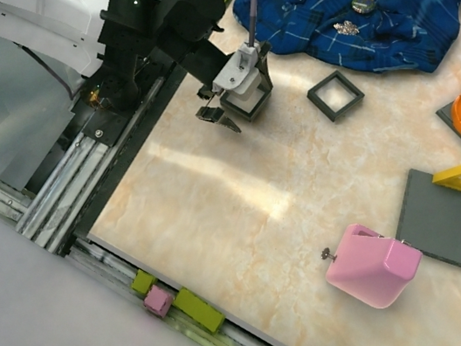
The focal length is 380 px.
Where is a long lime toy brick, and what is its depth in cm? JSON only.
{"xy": [208, 321], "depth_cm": 57.0}
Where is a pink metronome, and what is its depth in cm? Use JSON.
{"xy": [363, 263], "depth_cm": 44.3}
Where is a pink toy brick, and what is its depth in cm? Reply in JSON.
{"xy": [156, 300], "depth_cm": 57.3}
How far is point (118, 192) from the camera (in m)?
0.684
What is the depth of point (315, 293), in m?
0.572
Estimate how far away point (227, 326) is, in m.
0.587
